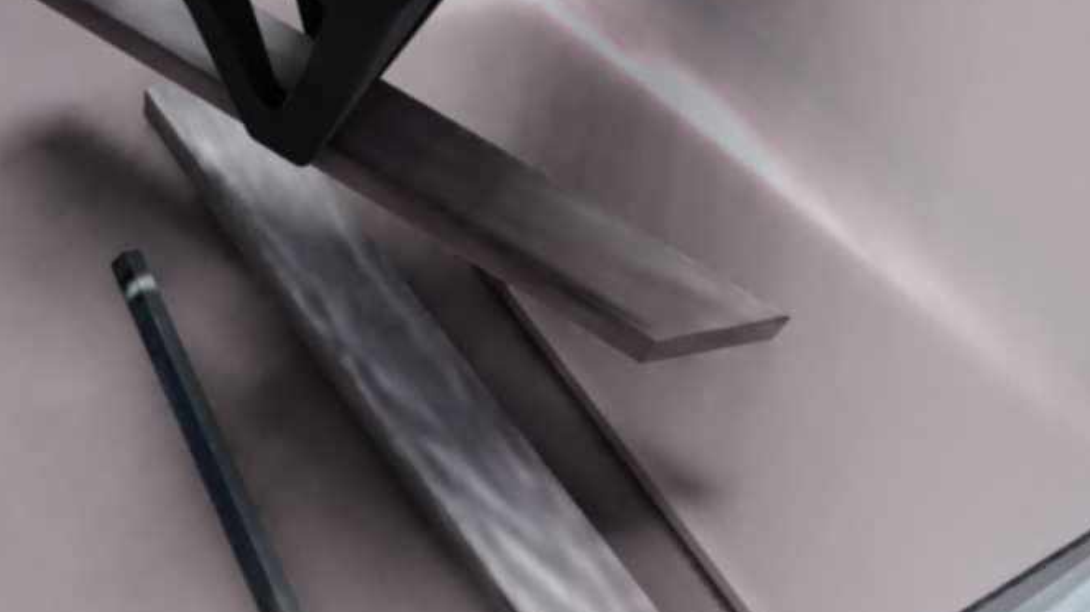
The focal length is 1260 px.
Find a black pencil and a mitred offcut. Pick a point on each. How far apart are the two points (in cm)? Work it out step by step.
Black pencil: pixel (250, 540), depth ≈ 25.6 cm
Mitred offcut: pixel (448, 196), depth ≈ 24.6 cm
Difference across the image ≈ 7.9 cm
Depth difference = 25.6 - 24.6 = 1.0 cm
Straight-line distance = sqrt(difference across the image^2 + depth difference^2) = sqrt(7.9^2 + 1.0^2) = 8.0 cm
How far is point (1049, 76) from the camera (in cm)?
38.4
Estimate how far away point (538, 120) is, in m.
0.339
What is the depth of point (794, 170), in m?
0.344
